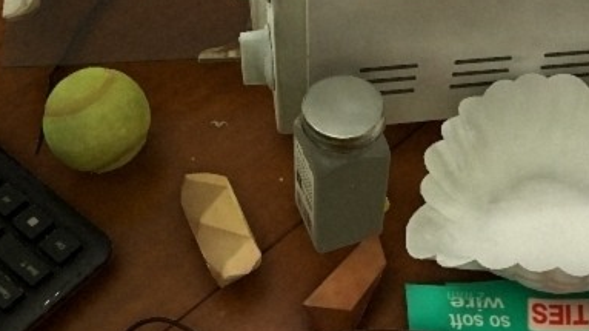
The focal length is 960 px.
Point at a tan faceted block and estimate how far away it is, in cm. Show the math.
Position in the image: (203, 205)
Edge pixels: (194, 235), (242, 213)
Size in pixels = √((242 − 194)² + (235 − 213)²) = 53 px
Physical size ≈ 3.0 cm
Depth = focal length × physical size ÷ size in pixels = 960 × 3.0 ÷ 53 = 54.3 cm
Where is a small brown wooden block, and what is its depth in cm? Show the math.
Position in the image: (351, 288)
Edge pixels: (316, 329), (384, 258)
Size in pixels = √((384 − 316)² + (329 − 258)²) = 98 px
Physical size ≈ 5.3 cm
Depth = focal length × physical size ÷ size in pixels = 960 × 5.3 ÷ 98 = 51.9 cm
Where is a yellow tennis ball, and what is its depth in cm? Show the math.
Position in the image: (111, 117)
Edge pixels: (43, 120), (150, 120)
Size in pixels = 150 − 43 = 107 px
Physical size ≈ 6.2 cm
Depth = focal length × physical size ÷ size in pixels = 960 × 6.2 ÷ 107 = 55.6 cm
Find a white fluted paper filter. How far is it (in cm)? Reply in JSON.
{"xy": [522, 196], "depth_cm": 57.7}
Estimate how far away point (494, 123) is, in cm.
56.5
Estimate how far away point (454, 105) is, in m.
0.576
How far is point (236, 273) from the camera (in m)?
0.520
